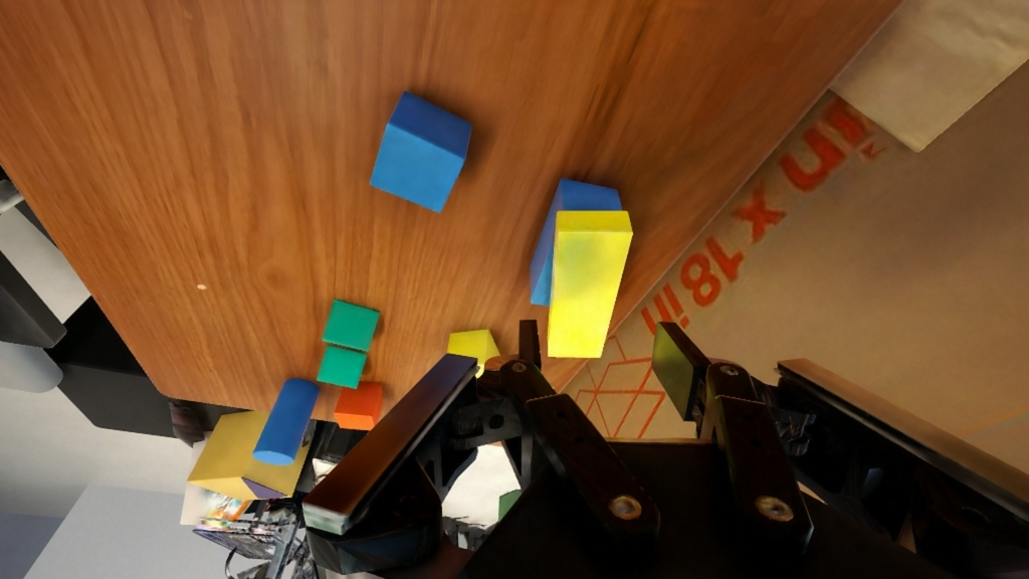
Give me the range from the camera to the blue cylinder at 281,425. Answer in a sentence.
The depth of the blue cylinder at 281,425 is 314 mm.
Quick check: width of the blue cylinder at 281,425? Answer in a sentence.
The breadth of the blue cylinder at 281,425 is about 30 mm.
Is the width of the long yellow block at 585,291 above 13 mm? Yes or no?
yes
would the blue cube at 419,178 be more than 70 mm across
Yes or no?
no
Tell me the distance from the viewpoint to the green triangular block at 359,327. Answer in a sentence.
The photo places the green triangular block at 359,327 at a depth of 266 mm.
Distance of the blue cube at 419,178 from the lens? Answer in a sentence.
The distance between the lens and the blue cube at 419,178 is 159 mm.
please estimate depth for the long yellow block at 585,291
Answer in a sentence.
In camera coordinates, the long yellow block at 585,291 has a depth of 184 mm.
